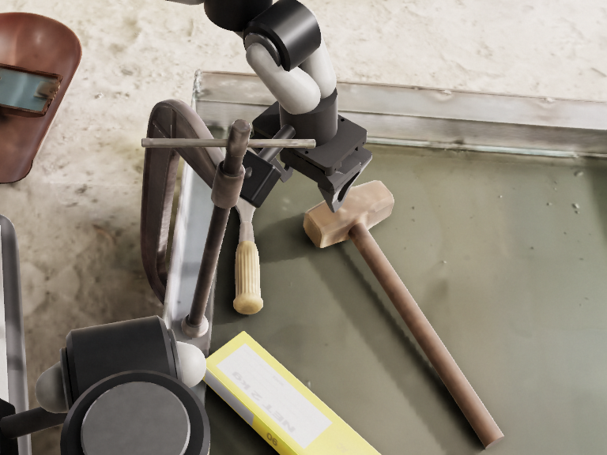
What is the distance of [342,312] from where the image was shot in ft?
2.912

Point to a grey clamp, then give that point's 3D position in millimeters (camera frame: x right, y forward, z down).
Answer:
(153, 233), at (-160, 865, 6)

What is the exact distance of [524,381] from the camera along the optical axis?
857mm

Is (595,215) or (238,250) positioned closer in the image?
(238,250)

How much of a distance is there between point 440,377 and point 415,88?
0.389 metres

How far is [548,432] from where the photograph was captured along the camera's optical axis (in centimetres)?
82.5

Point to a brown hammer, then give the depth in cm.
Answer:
[364, 201], 92.3 cm

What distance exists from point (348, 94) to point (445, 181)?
0.163m

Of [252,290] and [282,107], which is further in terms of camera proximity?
[252,290]

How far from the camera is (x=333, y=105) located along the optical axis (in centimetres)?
76.7

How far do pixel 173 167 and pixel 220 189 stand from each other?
0.104 m

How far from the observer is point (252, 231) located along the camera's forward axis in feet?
3.018

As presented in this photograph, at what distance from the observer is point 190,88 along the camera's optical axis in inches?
49.94

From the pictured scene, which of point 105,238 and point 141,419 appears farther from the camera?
point 105,238

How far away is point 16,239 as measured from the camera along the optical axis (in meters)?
0.935

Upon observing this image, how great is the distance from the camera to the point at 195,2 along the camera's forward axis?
738 mm

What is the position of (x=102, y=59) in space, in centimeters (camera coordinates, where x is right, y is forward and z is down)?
(-32.1, 129.3, -26.8)

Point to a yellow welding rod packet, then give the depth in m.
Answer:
(268,387), 0.788 m

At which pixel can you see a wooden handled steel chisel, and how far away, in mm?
[246,291], 855 mm

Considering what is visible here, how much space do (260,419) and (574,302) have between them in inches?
15.57

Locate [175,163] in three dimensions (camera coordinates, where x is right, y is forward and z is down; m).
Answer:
(-0.120, 0.764, -0.060)
